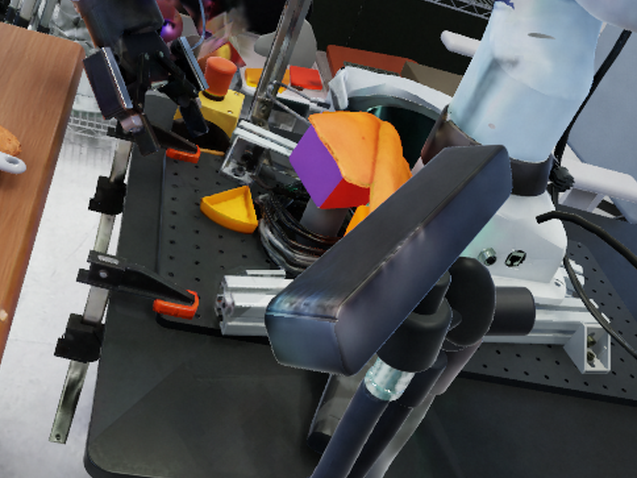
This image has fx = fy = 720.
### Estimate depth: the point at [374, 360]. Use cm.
Around 61.9 centimeters.

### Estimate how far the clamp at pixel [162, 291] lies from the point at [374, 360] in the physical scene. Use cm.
Around 19.7 centimeters.

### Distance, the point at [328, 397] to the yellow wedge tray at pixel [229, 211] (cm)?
Around 28.0 centimeters.

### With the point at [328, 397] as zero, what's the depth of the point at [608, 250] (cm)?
Around 50.9 centimeters.

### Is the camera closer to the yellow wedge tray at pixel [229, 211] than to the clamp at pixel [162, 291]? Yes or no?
No.

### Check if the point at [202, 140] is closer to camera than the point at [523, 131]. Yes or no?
No.

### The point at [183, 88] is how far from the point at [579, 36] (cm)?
Around 39.3 centimeters.

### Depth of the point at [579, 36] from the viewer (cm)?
Around 68.3 centimeters.

